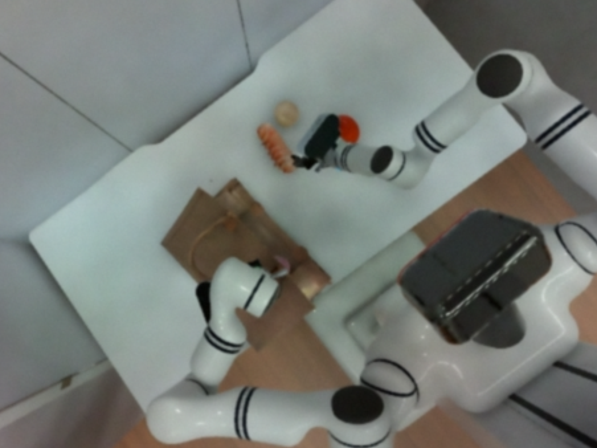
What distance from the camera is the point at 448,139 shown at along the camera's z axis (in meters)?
0.719

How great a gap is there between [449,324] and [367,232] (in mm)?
644

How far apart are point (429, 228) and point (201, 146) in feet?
3.638

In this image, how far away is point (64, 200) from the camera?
3.664 feet

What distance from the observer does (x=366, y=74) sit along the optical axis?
1.197 metres

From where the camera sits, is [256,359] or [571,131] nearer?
[571,131]

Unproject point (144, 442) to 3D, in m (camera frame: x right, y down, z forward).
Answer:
(-0.649, 0.922, 1.797)

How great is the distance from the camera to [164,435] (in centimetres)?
59.1

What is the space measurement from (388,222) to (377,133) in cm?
23.2

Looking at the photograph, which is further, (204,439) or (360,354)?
(204,439)

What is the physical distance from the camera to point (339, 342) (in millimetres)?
1556

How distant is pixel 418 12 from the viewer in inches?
47.84

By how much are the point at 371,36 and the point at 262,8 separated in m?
0.337

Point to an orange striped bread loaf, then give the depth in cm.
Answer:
(285, 162), 111.4 cm

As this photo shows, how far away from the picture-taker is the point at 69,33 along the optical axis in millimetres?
679

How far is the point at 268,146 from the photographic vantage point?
3.702 feet

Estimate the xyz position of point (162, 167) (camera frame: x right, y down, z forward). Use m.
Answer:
(-0.367, -0.151, 1.162)

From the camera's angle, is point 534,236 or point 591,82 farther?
point 591,82
